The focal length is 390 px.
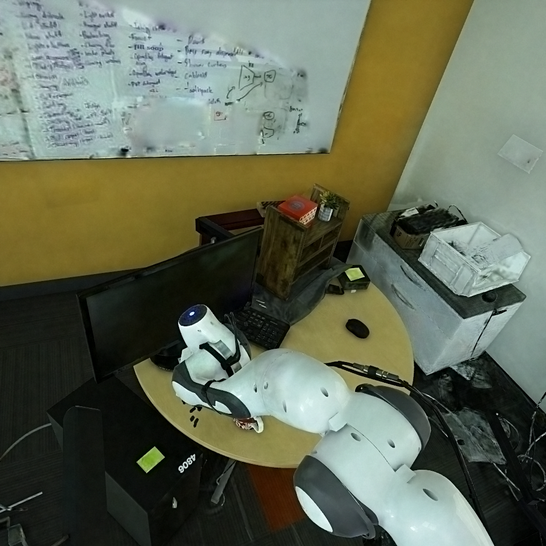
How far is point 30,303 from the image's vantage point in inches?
88.77

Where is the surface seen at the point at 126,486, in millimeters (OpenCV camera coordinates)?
(-444, 644, 1188)

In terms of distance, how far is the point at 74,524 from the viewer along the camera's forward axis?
421 mm

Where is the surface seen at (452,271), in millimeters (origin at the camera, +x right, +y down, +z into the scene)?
(934, -10, 2039)

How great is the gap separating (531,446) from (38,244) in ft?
9.161

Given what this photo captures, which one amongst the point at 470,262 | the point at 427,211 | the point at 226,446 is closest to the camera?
the point at 226,446

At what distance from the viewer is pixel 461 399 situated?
2257 mm

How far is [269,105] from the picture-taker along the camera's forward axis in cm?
209.8

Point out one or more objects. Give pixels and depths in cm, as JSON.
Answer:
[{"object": "red box", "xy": [292, 208], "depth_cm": 141.3}, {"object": "white bin", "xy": [463, 265], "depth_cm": 198.3}, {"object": "potted plant", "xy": [327, 206], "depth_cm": 153.0}]

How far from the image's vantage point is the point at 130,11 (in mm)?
1596

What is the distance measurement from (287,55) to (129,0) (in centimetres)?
75.4

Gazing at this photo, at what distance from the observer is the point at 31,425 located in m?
1.751

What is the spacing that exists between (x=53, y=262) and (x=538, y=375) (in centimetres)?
276.9

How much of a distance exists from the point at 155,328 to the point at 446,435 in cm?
160.5

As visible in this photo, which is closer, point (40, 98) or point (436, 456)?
point (40, 98)

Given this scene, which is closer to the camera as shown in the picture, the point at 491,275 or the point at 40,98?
the point at 40,98

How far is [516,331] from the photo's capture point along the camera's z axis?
2.240 m

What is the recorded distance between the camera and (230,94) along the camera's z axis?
6.479 feet
